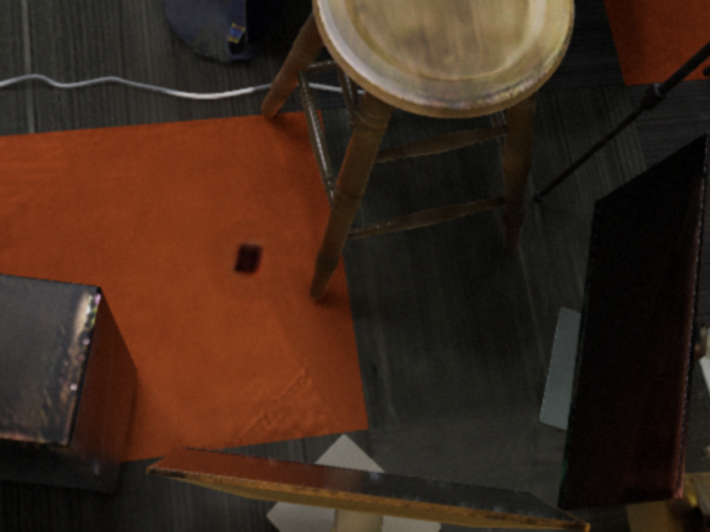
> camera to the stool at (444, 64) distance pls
Looks like 133 centimetres.
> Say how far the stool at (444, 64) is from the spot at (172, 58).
It's about 79 centimetres.
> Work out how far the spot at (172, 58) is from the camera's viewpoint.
196 centimetres or so.
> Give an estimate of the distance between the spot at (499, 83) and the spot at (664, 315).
About 40 centimetres.
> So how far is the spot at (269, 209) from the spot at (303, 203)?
roughly 6 centimetres
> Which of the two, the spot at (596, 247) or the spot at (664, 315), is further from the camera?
The spot at (596, 247) sits farther back.
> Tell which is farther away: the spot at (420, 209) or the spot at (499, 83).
That's the spot at (420, 209).
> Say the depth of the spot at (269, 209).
188 centimetres, roughly.
